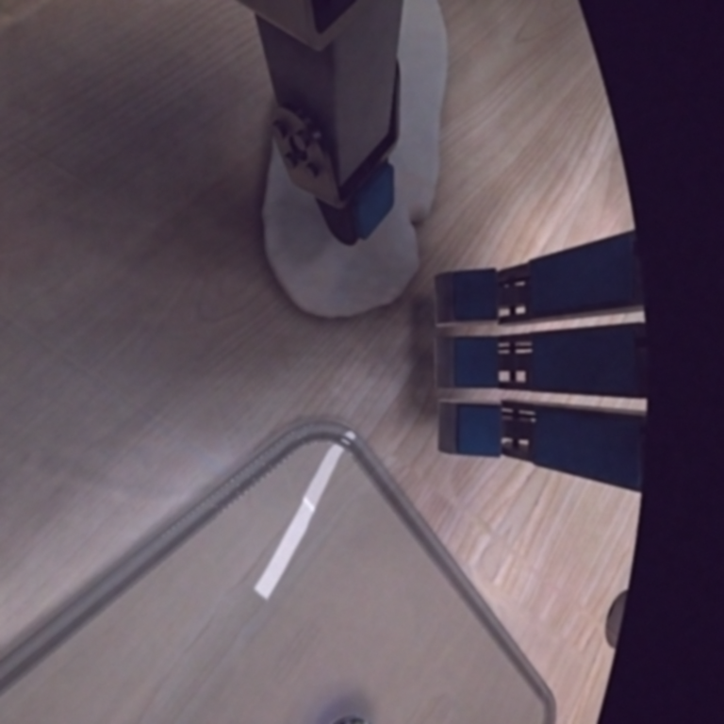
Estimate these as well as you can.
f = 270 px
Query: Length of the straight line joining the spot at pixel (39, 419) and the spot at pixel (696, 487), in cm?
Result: Straight line: 16.4 centimeters.
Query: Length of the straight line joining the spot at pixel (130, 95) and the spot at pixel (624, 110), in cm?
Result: Straight line: 17.0 centimeters.
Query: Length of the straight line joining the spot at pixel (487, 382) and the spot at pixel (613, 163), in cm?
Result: Straight line: 23.9 centimeters.
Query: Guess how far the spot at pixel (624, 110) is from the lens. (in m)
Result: The depth is 0.012 meters.
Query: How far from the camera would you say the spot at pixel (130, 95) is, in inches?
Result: I'd say 4.2 inches.
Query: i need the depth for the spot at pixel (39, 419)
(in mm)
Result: Somewhere near 101 millimeters.
